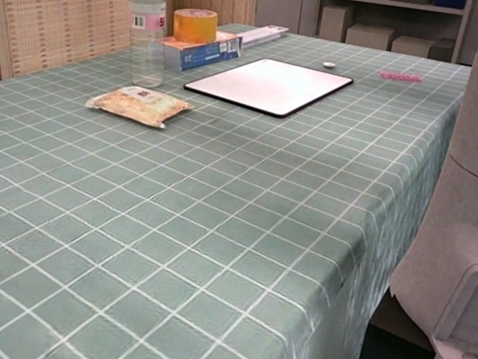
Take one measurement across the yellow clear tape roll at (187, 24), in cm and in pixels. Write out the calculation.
Actual size: about 9.4 cm
Edge pixels: (173, 26), (216, 26)
Apparent size = 216 - 173 = 43 px
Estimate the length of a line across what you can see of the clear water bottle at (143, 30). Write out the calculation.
Actual size: about 6.3 cm
Edge pixels: (129, 30), (164, 30)
Apparent size = 164 - 129 = 35 px
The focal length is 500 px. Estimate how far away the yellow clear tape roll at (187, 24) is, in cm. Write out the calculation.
Depth = focal length * actual size / apparent size = 500 * 9.4 / 43 = 109.3 cm
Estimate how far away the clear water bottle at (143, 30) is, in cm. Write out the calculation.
Depth = focal length * actual size / apparent size = 500 * 6.3 / 35 = 90.0 cm
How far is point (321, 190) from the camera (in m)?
0.628
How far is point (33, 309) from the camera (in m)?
0.416
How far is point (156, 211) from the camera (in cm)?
56.1
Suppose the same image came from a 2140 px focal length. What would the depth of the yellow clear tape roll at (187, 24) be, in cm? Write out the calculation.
Depth = focal length * actual size / apparent size = 2140 * 9.4 / 43 = 467.8 cm
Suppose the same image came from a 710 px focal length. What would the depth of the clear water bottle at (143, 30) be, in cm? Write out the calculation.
Depth = focal length * actual size / apparent size = 710 * 6.3 / 35 = 127.8 cm
